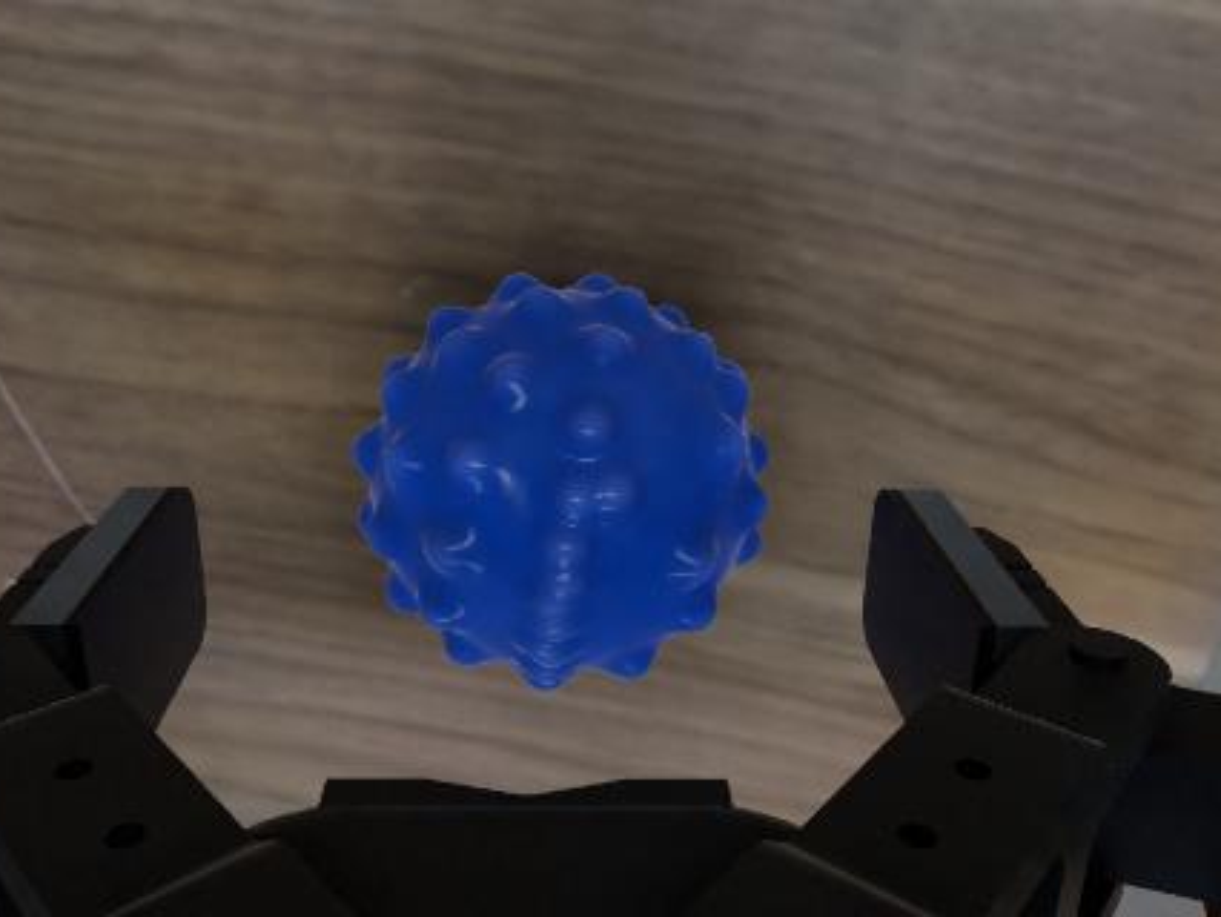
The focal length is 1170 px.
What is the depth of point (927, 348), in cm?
20.0
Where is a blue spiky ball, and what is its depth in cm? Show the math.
Location: (611, 471)
Edge pixels: (421, 349), (710, 623)
Apparent size = √((710 − 421)² + (623 − 349)²) = 398 px
Actual size ≈ 5.5 cm
Depth = focal length × actual size / apparent size = 1170 × 5.5 / 398 = 16.2 cm
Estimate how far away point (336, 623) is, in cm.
22.3
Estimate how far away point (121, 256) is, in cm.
19.8
